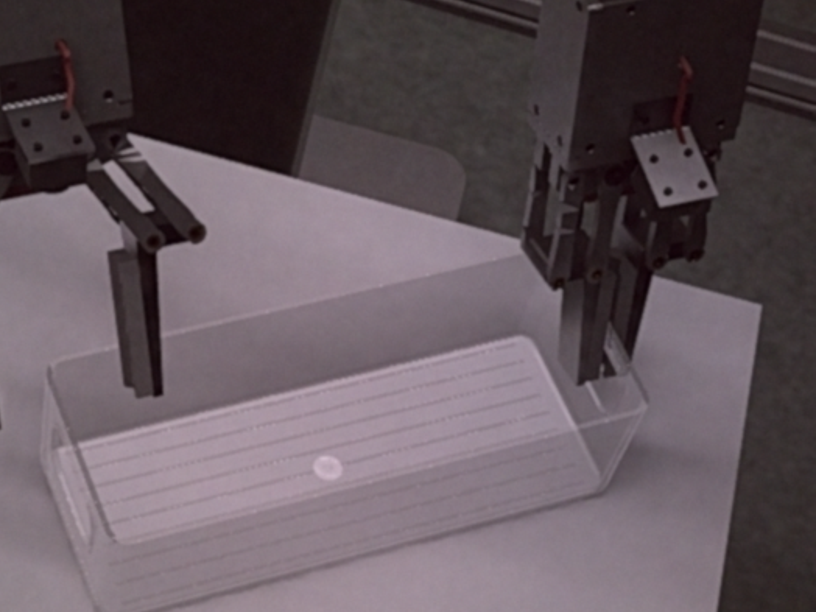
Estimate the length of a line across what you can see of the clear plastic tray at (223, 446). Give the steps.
True size ≈ 11.8 cm
Opposite edges: (309, 299), (377, 552)
Size in the image = √((377 - 309)² + (552 - 299)²) = 262 px
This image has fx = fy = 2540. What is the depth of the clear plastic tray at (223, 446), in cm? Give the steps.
Depth = focal length · true size / size in the image = 2540 · 11.8 / 262 = 114.4 cm
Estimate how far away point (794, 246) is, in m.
2.144
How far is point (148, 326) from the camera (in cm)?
106.4
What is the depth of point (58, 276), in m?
1.220
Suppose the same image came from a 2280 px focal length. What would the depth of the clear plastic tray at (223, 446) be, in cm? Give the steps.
Depth = focal length · true size / size in the image = 2280 · 11.8 / 262 = 102.7 cm
